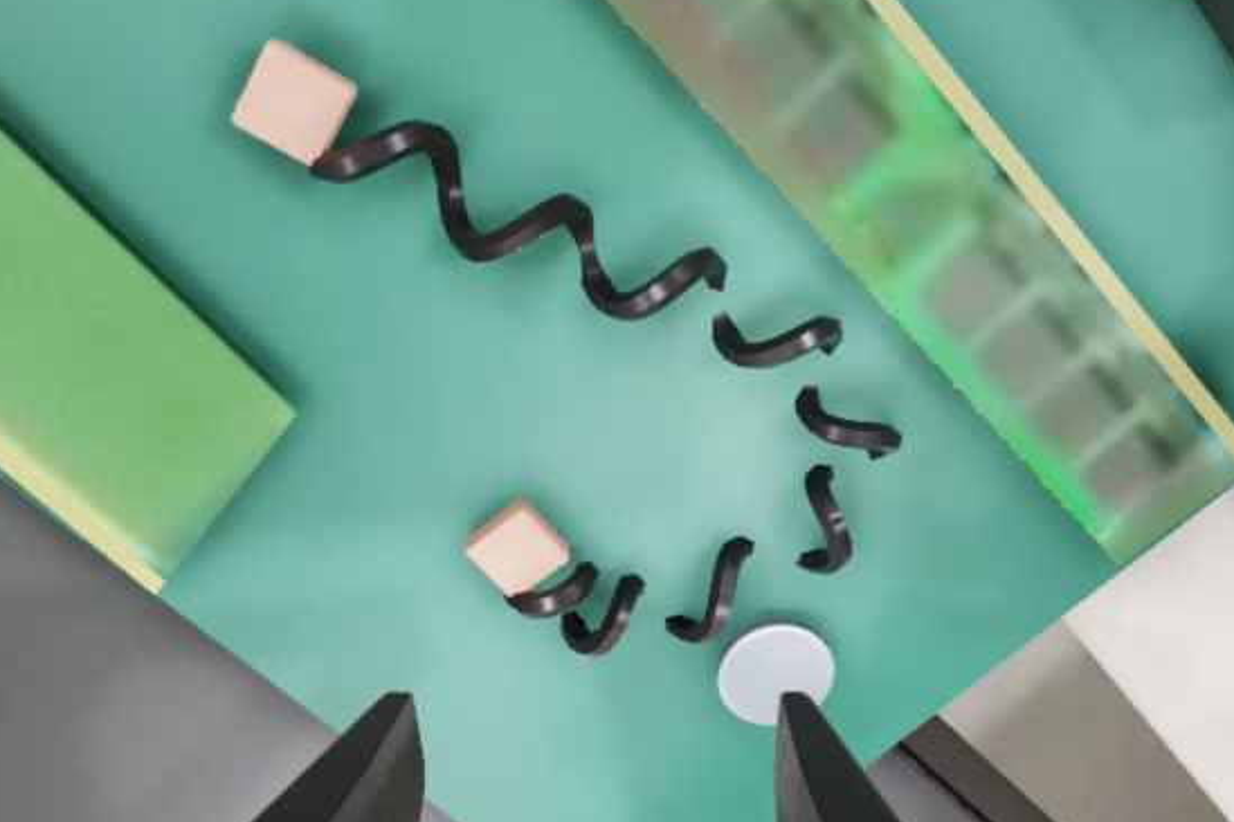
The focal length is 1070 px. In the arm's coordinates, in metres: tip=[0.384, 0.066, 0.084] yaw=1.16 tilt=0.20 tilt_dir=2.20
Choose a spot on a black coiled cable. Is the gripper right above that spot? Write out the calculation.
Black coiled cable: at (304, 113)
Spot straight below the gripper: (584, 532)
Offset right in the picture ≈ -0.034 m
Offset up in the picture ≈ 0.065 m
Picture right, in the arm's axes = (cos(yaw), sin(yaw)) = (cos(1.16), sin(1.16)) = (0.399, 0.917)
Picture up, in the arm's axes = (-sin(yaw), cos(yaw)) = (-0.917, 0.399)
Move = offset right × picture right + offset up × picture up = -0.034 × (0.399, 0.917) + 0.065 × (-0.917, 0.399) = (-0.073, -0.005) m
Target = tip + move = (0.384, 0.066) + (-0.073, -0.005) = (0.311, 0.061) m
Length of the move = √((-0.073)² + (-0.005)²) = 0.073 m
Lined up (within 0.02 m)? 0.073 ≥ 0.02, so no
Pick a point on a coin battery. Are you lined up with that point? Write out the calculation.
Coin battery: at (778, 656)
Spot straight below the gripper: (584, 532)
Offset right in the picture ≈ 0.032 m
Offset up in the picture ≈ -0.023 m
Picture right, in the arm's axes = (cos(yaw), sin(yaw)) = (cos(1.16), sin(1.16)) = (0.399, 0.917)
Picture up, in the arm's axes = (-sin(yaw), cos(yaw)) = (-0.917, 0.399)
Move = offset right × picture right + offset up × picture up = 0.032 × (0.399, 0.917) + (-0.023) × (-0.917, 0.399) = (0.034, 0.020) m
Target = tip + move = (0.384, 0.066) + (0.034, 0.020) = (0.418, 0.086) m
Length of the move = √(0.034² + 0.020²) = 0.039 m
Lined up (within 0.02 m)? 0.039 ≥ 0.02, so no
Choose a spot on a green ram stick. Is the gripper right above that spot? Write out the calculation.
Green ram stick: at (1008, 281)
Spot straight below the gripper: (584, 532)
Offset right in the picture ≈ 0.064 m
Offset up in the picture ≈ 0.040 m
Picture right, in the arm's axes = (cos(yaw), sin(yaw)) = (cos(1.16), sin(1.16)) = (0.399, 0.917)
Picture up, in the arm's axes = (-sin(yaw), cos(yaw)) = (-0.917, 0.399)
Move = offset right × picture right + offset up × picture up = 0.064 × (0.399, 0.917) + 0.040 × (-0.917, 0.399) = (-0.011, 0.075) m
Target = tip + move = (0.384, 0.066) + (-0.011, 0.075) = (0.373, 0.141) m
Length of the move = √((-0.011)² + 0.075²) = 0.076 m
Lined up (within 0.02 m)? 0.076 ≥ 0.02, so no
